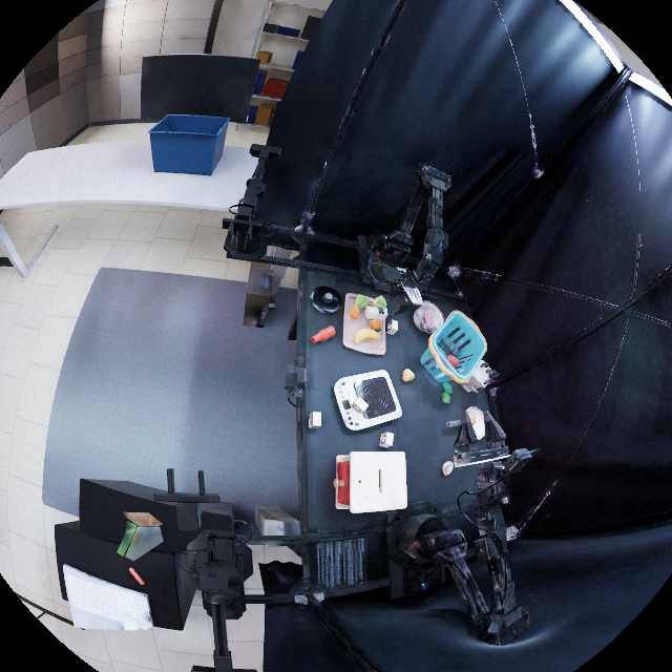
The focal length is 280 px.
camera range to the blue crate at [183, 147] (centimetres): 96.0
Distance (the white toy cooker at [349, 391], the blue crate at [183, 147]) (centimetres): 126.3
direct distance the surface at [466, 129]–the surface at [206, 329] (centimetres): 158.8
